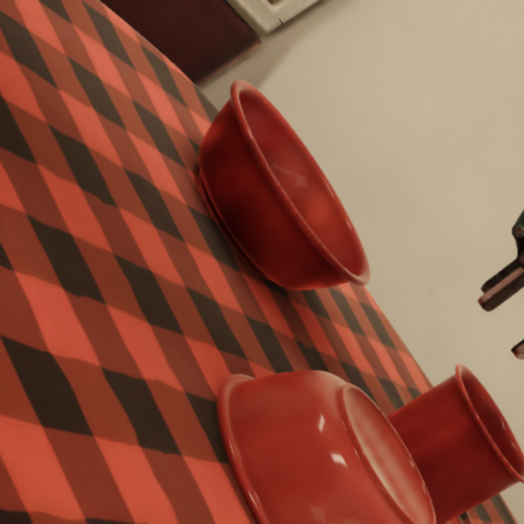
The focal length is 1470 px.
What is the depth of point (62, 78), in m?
0.836
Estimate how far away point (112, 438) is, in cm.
61.9
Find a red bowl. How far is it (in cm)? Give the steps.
Location: (310, 222)
Opposite edges: (217, 114), (328, 287)
Apparent size = √((328 − 217)² + (287 − 114)²) = 206 px
True size ≈ 13.5 cm
Depth = focal length × true size ÷ apparent size = 1470 × 13.5 ÷ 206 = 96.3 cm
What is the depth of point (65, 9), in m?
0.921
